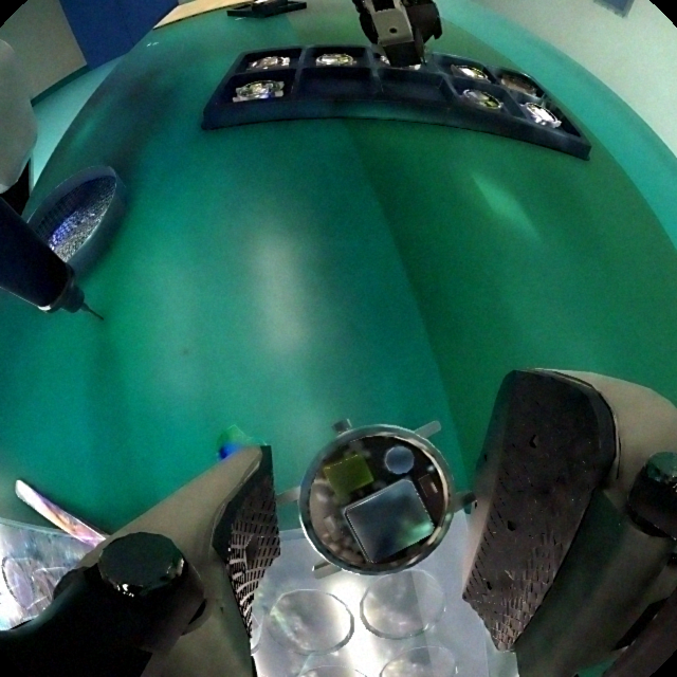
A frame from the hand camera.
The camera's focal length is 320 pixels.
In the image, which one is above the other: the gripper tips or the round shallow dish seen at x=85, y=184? the round shallow dish seen at x=85, y=184
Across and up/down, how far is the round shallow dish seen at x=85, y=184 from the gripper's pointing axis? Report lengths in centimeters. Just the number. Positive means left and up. (+22, +14)
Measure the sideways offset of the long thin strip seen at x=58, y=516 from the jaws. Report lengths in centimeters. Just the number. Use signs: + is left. +16
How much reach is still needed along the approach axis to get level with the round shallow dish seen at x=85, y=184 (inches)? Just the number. 5
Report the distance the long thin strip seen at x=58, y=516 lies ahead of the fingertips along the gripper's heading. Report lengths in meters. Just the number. 0.02
